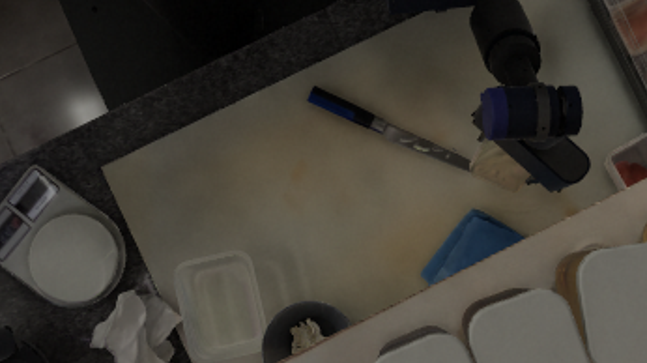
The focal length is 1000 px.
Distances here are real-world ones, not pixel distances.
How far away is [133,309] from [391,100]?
0.51m

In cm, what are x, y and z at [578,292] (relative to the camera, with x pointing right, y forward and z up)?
(22.8, 88.4, -10.0)

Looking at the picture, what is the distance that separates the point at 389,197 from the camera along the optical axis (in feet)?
5.11

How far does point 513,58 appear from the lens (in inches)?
46.84

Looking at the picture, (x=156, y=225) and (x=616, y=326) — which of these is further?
(x=156, y=225)

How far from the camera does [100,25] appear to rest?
7.040 feet

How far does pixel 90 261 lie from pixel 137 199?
118mm

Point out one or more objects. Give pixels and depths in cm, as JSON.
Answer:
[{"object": "white kitchen scale", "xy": [47, 221], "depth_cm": 157.9}]

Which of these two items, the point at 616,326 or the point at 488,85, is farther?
the point at 488,85

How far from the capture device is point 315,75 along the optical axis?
157.6 centimetres

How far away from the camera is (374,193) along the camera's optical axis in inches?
61.40

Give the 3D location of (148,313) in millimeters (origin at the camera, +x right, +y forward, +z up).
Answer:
(-268, 1553, -203)

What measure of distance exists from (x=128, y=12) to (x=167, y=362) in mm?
884

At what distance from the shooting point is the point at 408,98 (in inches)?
61.62

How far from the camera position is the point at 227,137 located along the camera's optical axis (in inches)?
62.18

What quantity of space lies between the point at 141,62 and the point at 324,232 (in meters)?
0.77

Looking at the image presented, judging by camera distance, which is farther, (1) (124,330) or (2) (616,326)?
(1) (124,330)

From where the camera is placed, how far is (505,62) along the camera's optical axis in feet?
3.93
